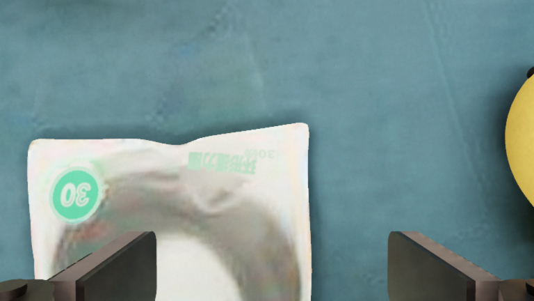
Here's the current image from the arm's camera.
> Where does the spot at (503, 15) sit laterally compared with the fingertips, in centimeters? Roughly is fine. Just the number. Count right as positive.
14
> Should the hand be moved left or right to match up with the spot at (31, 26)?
left
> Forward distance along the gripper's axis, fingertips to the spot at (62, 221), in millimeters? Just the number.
96
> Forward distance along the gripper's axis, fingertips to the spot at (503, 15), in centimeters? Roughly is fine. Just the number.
10
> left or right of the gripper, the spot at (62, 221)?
left
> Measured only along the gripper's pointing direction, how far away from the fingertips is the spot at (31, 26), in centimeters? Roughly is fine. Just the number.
11
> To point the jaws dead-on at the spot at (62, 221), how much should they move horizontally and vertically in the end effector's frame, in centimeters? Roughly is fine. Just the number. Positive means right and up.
-12, -1
